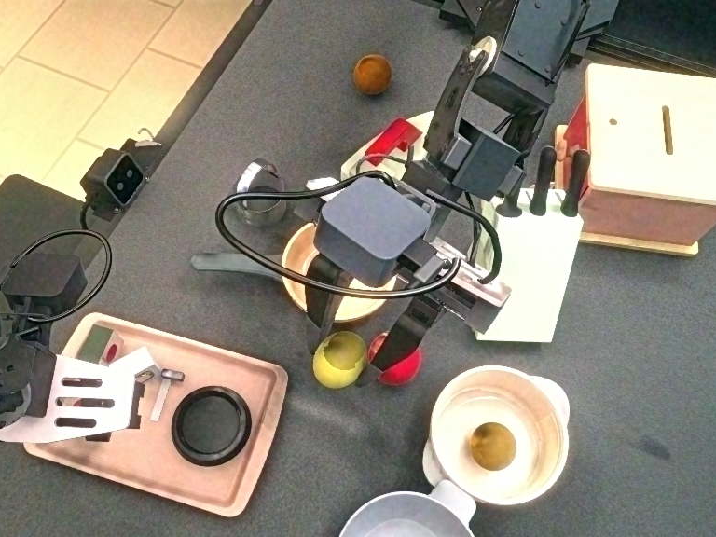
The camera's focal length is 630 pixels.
Prompt: the depth at the yellow round toy @ (345, 362)? (in mm) Answer in a sentence.
Response: The yellow round toy @ (345, 362) has a depth from the camera of 435 mm.

Prompt: the depth at the knife @ (540, 206)? (in mm) Answer in a sentence.
Response: The knife @ (540, 206) has a depth from the camera of 548 mm.

Prompt: the depth at the golden-brown round toy @ (491, 436)? (in mm) Answer in a sentence.
Response: The golden-brown round toy @ (491, 436) has a depth from the camera of 558 mm.

Prompt: the depth at point (121, 276)? (in mm) Answer in a sentence.
Response: Point (121, 276) has a depth from the camera of 656 mm.

Prompt: the depth at the black round dish @ (216, 438)? (in mm) Answer in a sentence.
Response: The black round dish @ (216, 438) has a depth from the camera of 581 mm.

